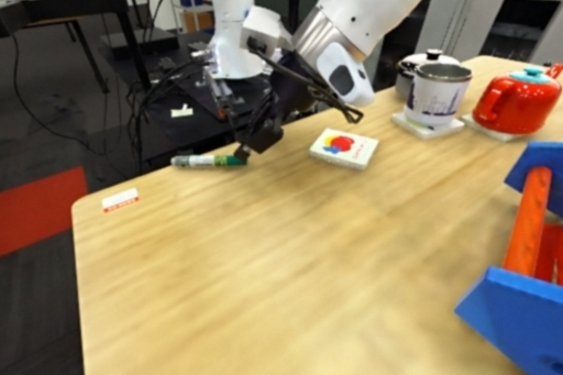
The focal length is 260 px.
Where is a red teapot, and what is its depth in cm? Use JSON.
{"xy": [529, 99], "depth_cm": 43.5}
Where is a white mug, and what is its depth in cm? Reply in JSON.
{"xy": [448, 90], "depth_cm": 45.4}
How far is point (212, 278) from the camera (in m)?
0.300
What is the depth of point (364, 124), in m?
0.555
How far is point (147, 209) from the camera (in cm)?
39.2
